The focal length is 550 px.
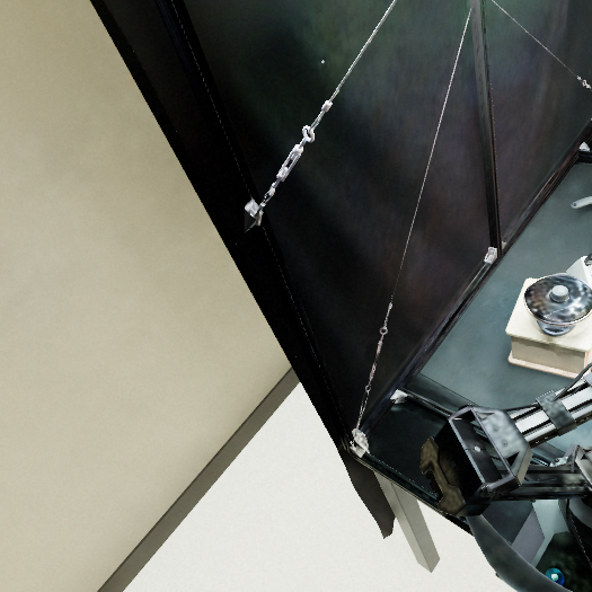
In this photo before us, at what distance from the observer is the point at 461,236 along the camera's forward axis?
47.38 inches

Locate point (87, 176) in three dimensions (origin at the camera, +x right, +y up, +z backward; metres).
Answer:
(-0.512, 0.294, -1.325)

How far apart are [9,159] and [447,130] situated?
3.040 feet

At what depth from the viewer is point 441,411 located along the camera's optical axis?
44.28 inches

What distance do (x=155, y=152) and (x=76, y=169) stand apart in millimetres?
221

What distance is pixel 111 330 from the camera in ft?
4.992

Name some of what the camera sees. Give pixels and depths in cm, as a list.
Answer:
- pot lid (558, 303): 101.0 cm

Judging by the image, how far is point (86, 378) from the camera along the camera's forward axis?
1.514 metres

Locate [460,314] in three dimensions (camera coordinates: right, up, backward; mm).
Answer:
(382, -41, -1281)

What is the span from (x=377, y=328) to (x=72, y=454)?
1020 millimetres

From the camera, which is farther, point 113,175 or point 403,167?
point 113,175

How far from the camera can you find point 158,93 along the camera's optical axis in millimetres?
575

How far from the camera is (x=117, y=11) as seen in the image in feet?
1.697

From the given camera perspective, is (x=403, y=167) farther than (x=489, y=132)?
No

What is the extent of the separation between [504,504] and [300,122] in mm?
747

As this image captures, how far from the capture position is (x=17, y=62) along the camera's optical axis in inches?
44.62

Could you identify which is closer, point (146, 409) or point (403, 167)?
point (403, 167)

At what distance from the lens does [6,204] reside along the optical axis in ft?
3.972
